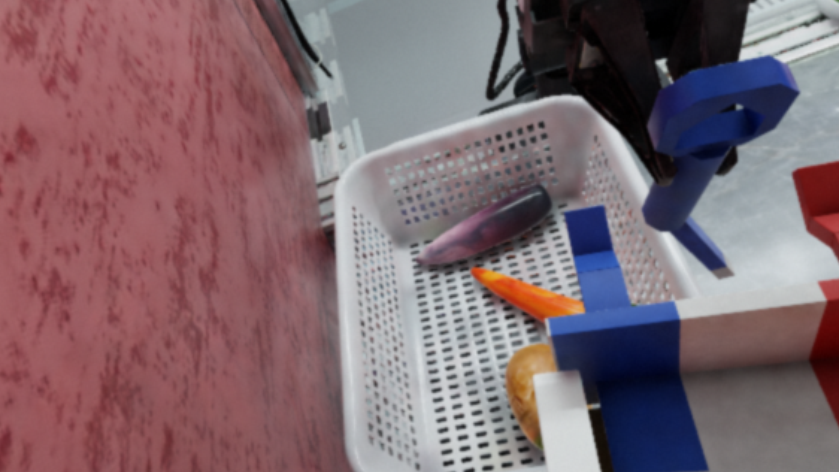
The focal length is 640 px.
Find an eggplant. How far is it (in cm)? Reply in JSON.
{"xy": [493, 227], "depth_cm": 62.9}
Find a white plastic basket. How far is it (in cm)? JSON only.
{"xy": [376, 206], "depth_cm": 67.3}
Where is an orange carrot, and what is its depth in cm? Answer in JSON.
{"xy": [545, 305], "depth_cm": 55.9}
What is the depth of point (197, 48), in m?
0.536
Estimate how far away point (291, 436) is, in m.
0.438
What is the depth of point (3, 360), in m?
0.215
